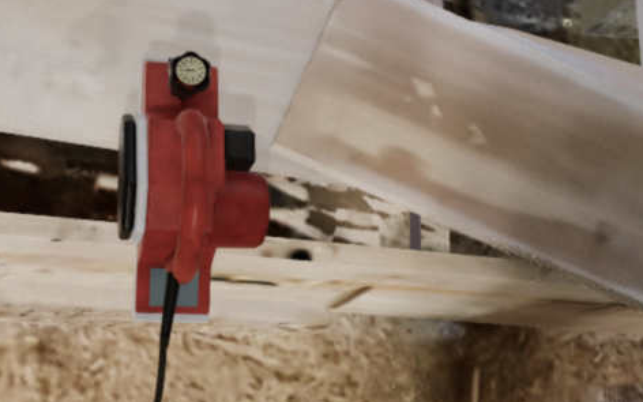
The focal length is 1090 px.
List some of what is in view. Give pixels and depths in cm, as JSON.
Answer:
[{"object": "short wide board", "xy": [403, 74], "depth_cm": 118.0}]

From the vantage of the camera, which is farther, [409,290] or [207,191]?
[409,290]

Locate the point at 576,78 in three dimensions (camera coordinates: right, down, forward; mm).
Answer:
(289, -139, 1232)

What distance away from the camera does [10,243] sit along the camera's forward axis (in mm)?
1089

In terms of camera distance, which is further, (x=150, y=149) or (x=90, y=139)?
(x=90, y=139)

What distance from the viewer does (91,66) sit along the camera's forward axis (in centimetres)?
112.4

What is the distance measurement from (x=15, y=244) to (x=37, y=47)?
0.669ft

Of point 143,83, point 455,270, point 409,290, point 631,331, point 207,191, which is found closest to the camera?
point 207,191

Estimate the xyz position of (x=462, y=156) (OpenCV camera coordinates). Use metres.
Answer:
(0.153, -0.049, 1.179)

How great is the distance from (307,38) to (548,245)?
0.346 metres

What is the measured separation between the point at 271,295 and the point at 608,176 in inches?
16.41

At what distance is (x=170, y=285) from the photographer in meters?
1.006

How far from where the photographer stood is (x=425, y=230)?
123.1cm

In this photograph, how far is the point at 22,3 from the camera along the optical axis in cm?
112.1

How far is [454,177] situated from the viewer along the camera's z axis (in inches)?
46.15

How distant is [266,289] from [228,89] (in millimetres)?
259

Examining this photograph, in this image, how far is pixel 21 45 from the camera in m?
1.110

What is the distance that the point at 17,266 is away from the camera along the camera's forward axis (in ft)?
3.920
